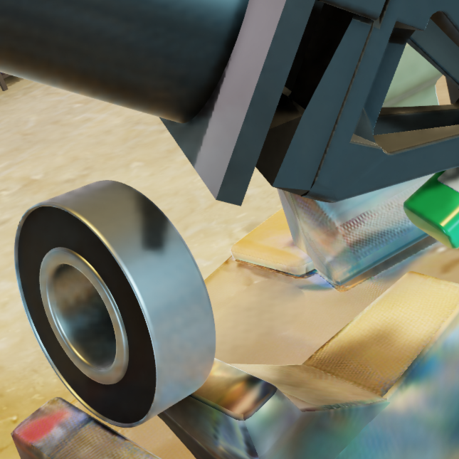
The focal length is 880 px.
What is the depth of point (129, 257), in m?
0.213
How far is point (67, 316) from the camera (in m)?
0.249
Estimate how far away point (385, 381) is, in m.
0.305
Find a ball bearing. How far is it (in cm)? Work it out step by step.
Location: (130, 348)
Endpoints: (62, 193), (169, 407)
Size in the image = sqrt((169 - 62)^2 + (407 - 193)^2) = 239 px
True size ≈ 6.1 cm
Depth = focal length * true size / size in the image = 880 * 6.1 / 239 = 22.5 cm
